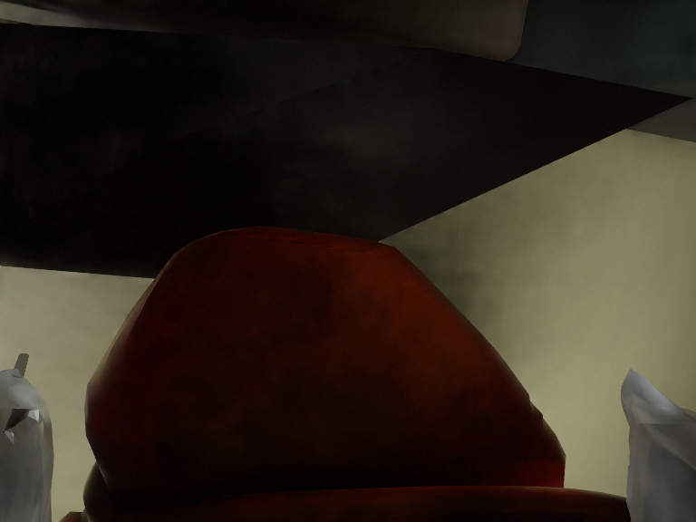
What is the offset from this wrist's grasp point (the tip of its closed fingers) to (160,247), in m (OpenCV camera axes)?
(-0.033, -0.031, 0.009)

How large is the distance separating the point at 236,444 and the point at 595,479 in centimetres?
22.9

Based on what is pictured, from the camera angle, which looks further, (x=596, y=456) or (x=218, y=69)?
(x=596, y=456)

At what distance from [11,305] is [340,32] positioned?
130mm

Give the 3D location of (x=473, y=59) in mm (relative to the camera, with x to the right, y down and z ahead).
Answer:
(14, -23, 72)

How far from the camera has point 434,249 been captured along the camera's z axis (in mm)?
220

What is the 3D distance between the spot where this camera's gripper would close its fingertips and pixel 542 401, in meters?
0.162

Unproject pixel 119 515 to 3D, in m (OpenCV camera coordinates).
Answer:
(-0.029, 0.032, 0.080)

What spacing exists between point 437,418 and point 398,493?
1.2 centimetres

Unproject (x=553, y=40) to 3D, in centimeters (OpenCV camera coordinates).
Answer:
(5.3, -5.7, 16.2)

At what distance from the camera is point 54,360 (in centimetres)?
19.0

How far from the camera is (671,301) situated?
254 mm

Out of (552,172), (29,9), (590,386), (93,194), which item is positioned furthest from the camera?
(590,386)

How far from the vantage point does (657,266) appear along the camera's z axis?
0.818 feet

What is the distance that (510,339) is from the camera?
236mm

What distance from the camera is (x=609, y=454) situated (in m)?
0.260

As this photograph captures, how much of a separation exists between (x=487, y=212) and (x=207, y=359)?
0.166m

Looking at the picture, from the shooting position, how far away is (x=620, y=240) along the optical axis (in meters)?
0.242

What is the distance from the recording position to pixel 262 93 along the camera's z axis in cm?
7.9

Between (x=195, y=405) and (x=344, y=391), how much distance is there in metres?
0.018

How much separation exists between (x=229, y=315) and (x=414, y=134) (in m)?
0.034

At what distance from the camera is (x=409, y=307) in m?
0.079

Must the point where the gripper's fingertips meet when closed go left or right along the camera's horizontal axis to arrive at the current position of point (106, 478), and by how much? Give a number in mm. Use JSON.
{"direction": "left", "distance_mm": 31}

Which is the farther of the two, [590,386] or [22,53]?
[590,386]

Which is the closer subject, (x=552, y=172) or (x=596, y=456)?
(x=552, y=172)

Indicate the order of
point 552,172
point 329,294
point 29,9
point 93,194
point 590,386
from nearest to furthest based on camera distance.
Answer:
point 329,294
point 93,194
point 29,9
point 552,172
point 590,386

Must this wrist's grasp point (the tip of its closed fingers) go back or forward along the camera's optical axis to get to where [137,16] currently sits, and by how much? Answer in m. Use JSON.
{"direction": "forward", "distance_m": 0.030}
